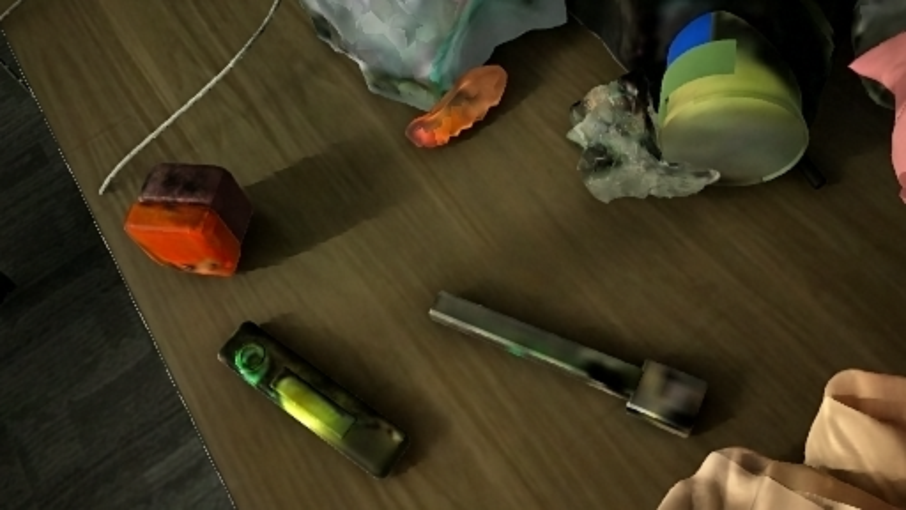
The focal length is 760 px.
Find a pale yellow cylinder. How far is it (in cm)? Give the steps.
Position in the image: (756, 123)
Edge pixels: (733, 14), (733, 185)
Size in the image = 185 - 14 = 171 px
Physical size: about 8.6 cm
Depth = focal length * physical size / size in the image = 760 * 8.6 / 171 = 38.2 cm
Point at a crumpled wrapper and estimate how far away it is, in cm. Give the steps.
Position in the image: (606, 131)
Edge pixels: (588, 92), (664, 196)
Size in the image = sqrt((664 - 588)^2 + (196 - 92)^2) = 129 px
Physical size: about 7.1 cm
Depth = focal length * physical size / size in the image = 760 * 7.1 / 129 = 41.8 cm
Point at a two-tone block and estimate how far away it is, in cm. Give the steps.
Position in the image: (193, 200)
Edge pixels: (139, 201), (245, 232)
Size in the image = sqrt((245 - 139)^2 + (232 - 201)^2) = 110 px
Physical size: about 5.5 cm
Depth = focal length * physical size / size in the image = 760 * 5.5 / 110 = 38.0 cm
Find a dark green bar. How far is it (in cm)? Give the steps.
Position in the image: (280, 372)
Edge pixels: (298, 419), (330, 377)
Size in the image = sqrt((330 - 298)^2 + (419 - 377)^2) = 53 px
Physical size: about 2.5 cm
Depth = focal length * physical size / size in the image = 760 * 2.5 / 53 = 35.8 cm
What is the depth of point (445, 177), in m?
0.428
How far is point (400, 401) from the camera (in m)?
0.371
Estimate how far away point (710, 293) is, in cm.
37.2
